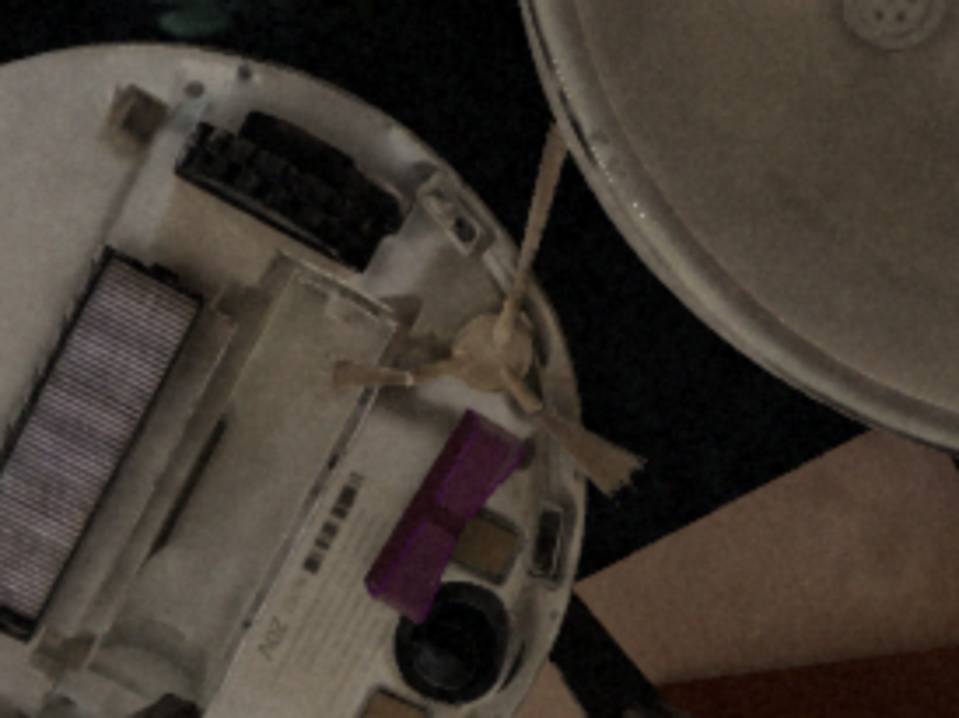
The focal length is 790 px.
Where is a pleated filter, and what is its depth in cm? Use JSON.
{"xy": [54, 478], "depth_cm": 29.9}
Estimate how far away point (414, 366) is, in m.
0.33
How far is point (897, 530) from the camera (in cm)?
126.2
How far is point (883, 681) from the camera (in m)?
1.18
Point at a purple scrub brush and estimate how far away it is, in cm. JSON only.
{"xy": [393, 572], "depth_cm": 28.2}
